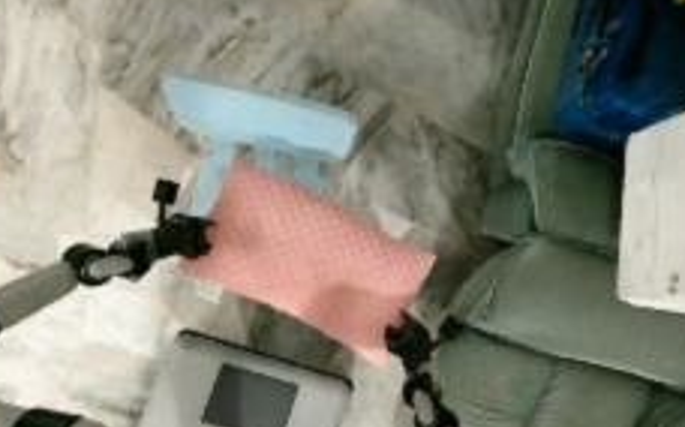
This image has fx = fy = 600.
<question>Work out whether the pink pillow at x=344, y=254 or pixel x=187, y=386 is the more distant one.</question>
<answer>Pixel x=187, y=386</answer>
<question>Camera distance of pixel x=413, y=344, in feet?</question>
<answer>Roughly 3.7 feet</answer>
<question>Is the gap between the camera and the suitcase at x=617, y=88 smaller than 8 feet? (yes/no)</question>
<answer>Yes</answer>
<question>Say the depth of pixel x=103, y=4. (in feet)</question>
<answer>Roughly 6.2 feet</answer>
<question>Depth to pixel x=145, y=248, please. (in feet)</question>
<answer>Roughly 3.5 feet</answer>
<question>What's the distance from my viewpoint to pixel x=458, y=368, in feet?</question>
<answer>Roughly 4.4 feet</answer>
